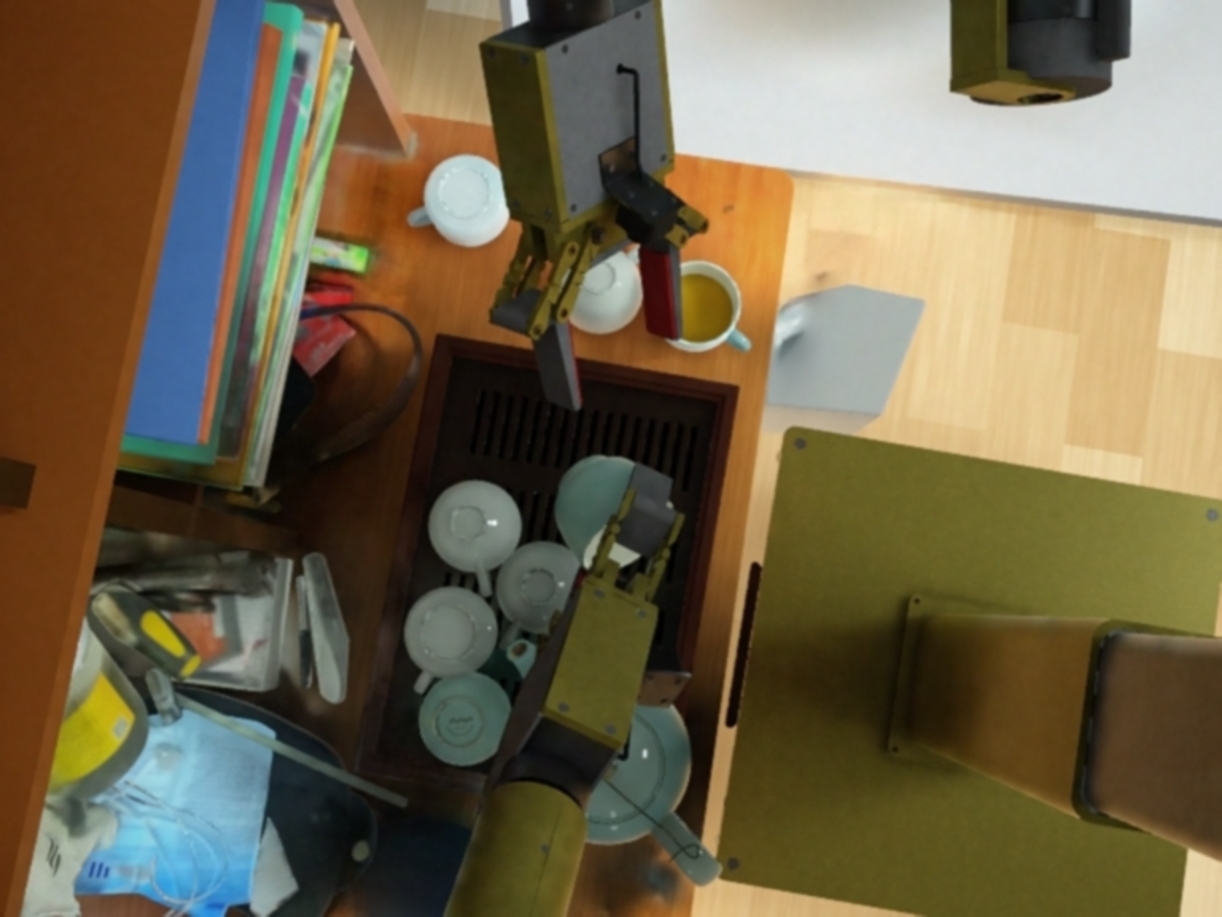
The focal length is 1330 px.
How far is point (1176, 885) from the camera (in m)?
1.424
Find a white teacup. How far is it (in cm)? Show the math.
Location: (443, 624)
Endpoints: (407, 649), (494, 615)
Span in pixels = √((494 − 407)² + (649 − 615)²) = 93 px
True span ≈ 6.3 cm
Depth = focal length × true span ÷ span in pixels = 1330 × 6.3 ÷ 93 = 90.1 cm
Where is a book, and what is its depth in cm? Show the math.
Location: (234, 397)
Endpoints: (229, 426), (298, 76)
Span in pixels = √((298 − 229)² + (426 − 76)²) = 357 px
True span ≈ 20.3 cm
Depth = focal length × true span ÷ span in pixels = 1330 × 20.3 ÷ 357 = 75.6 cm
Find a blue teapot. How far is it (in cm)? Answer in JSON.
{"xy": [672, 742], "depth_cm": 83.4}
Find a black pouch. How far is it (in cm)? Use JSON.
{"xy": [323, 850], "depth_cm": 92.0}
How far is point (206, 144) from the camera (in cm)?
71.9
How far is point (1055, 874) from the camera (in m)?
1.426
